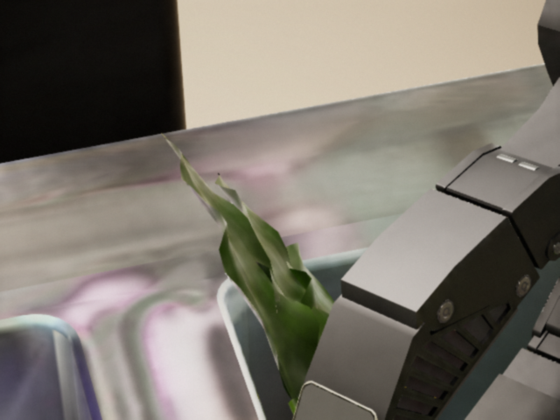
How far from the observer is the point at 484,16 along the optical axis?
2.115 m

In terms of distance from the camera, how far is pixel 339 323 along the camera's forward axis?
49.9 cm

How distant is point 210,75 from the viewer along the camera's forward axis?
6.737 ft

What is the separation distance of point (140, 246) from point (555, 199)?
0.217 m

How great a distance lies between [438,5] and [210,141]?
143.4 centimetres

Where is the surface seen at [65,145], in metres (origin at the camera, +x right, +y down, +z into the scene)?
(-0.103, -0.031, 1.016)

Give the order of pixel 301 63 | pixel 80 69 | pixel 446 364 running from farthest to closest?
pixel 301 63, pixel 80 69, pixel 446 364

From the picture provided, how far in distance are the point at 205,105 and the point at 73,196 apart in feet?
4.342

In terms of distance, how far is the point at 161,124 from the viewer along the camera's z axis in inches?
40.35

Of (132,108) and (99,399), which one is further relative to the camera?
(132,108)

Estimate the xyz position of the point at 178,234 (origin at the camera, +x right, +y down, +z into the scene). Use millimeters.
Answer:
(-33, 8, 697)

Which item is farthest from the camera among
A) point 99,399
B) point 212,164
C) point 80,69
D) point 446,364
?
point 80,69

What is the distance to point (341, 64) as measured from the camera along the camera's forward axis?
81.19 inches

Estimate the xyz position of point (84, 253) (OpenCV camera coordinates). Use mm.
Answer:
(-64, 14, 691)

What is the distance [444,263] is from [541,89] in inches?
10.15

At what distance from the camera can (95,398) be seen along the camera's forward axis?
64.7 centimetres

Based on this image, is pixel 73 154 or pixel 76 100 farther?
pixel 76 100

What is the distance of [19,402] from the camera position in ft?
2.280

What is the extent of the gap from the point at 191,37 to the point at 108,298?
4.708ft

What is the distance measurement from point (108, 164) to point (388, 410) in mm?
248

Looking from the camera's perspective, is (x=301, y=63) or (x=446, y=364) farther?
(x=301, y=63)

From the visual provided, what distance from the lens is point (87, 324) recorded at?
2.201 feet

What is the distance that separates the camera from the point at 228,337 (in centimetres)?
66.5
